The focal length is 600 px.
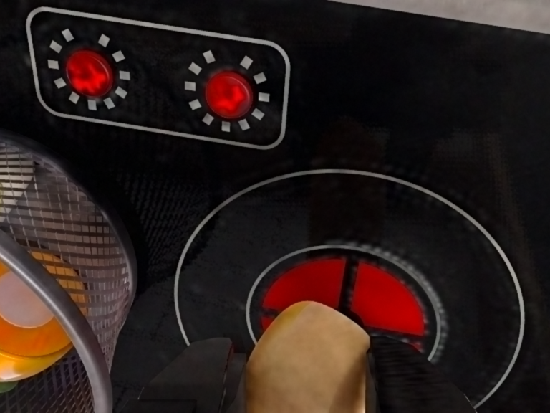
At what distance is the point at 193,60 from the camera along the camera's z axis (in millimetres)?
151

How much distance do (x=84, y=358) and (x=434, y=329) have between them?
0.100m

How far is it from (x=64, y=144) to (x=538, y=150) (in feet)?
0.415

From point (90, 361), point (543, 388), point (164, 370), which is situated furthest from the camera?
point (543, 388)

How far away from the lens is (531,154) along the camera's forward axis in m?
0.145

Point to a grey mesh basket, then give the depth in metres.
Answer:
[35,222], 0.185 metres

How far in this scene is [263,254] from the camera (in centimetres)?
17.7

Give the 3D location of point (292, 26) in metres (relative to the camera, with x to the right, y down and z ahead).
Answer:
(0.004, -0.042, 0.141)

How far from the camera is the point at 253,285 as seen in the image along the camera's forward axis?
0.184m

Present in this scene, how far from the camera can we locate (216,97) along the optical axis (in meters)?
0.152

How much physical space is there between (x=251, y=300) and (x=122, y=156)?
0.058 m

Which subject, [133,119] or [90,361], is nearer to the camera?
[90,361]

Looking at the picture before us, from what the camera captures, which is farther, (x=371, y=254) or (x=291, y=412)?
(x=371, y=254)

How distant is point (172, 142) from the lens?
16.4 centimetres

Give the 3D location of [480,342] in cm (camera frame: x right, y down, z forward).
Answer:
(6.2, 4.1, 17.9)

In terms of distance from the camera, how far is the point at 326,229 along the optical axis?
0.553ft

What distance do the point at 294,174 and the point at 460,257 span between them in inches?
2.04

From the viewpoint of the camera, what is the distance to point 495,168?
149 millimetres
